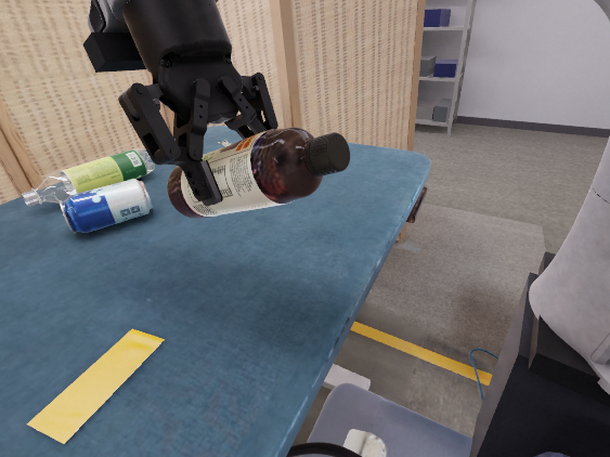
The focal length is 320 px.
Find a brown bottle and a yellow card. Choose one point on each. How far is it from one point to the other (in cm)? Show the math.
Brown bottle: pixel (282, 175), depth ≈ 23.8 cm
Yellow card: pixel (109, 379), depth ≈ 30.9 cm
Gap across the image ≈ 25.7 cm
Depth gap = 30.9 - 23.8 = 7.1 cm
Straight-line distance = sqrt(gap across the image^2 + depth gap^2) = sqrt(25.7^2 + 7.1^2) = 26.7 cm
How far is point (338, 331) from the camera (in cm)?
35.2
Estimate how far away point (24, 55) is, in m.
0.83
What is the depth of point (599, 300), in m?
0.28
